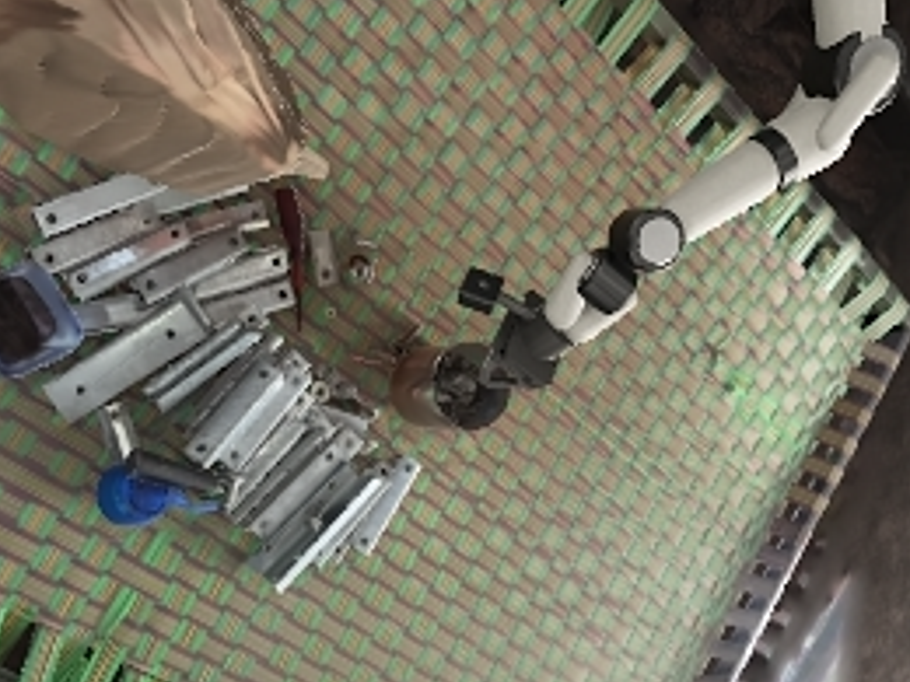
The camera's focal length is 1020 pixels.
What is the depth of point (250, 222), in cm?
120.2
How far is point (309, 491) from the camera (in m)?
1.240
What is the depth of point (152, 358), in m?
1.137
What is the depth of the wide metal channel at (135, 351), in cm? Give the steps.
Physical size ≈ 19.5 cm
Opposite edges: (56, 405), (201, 308)
Apparent size = √((201 − 56)² + (405 − 308)²) = 174 px
Distance = focal length × physical size / apparent size = 1020 × 19.5 / 174 = 114.3 cm
